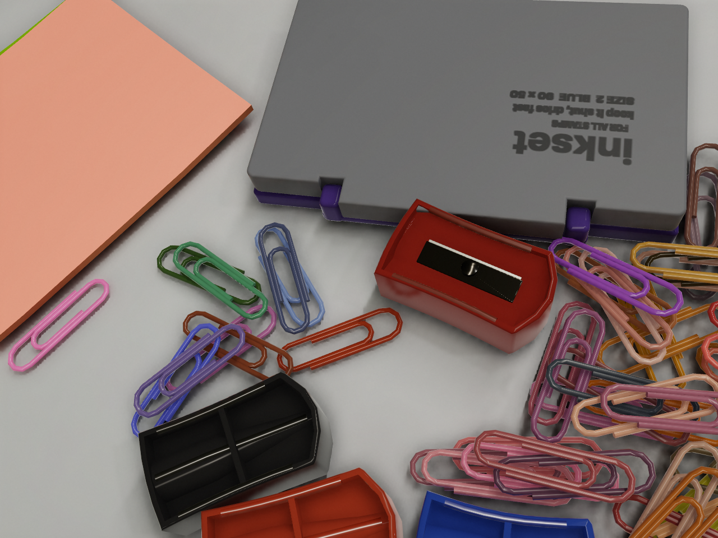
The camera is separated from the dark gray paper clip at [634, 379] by 135 millimeters.
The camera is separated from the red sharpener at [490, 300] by 142 millimeters.
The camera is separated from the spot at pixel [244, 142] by 184 millimeters.
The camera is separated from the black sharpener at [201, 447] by 137 millimeters.
